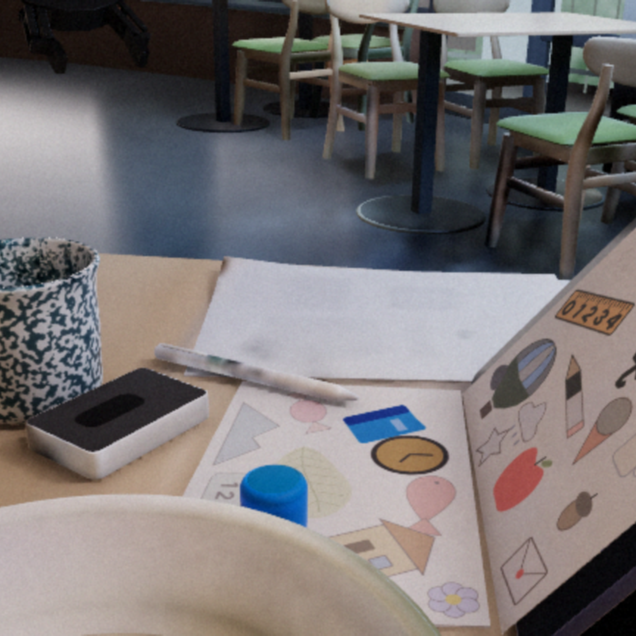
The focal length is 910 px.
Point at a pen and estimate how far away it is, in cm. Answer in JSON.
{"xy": [315, 386], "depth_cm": 56.5}
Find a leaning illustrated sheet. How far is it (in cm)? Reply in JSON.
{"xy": [629, 329], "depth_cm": 46.8}
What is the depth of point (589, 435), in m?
0.432
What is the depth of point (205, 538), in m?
0.290
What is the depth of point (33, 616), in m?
0.284
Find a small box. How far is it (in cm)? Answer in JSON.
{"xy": [136, 402], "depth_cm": 52.5}
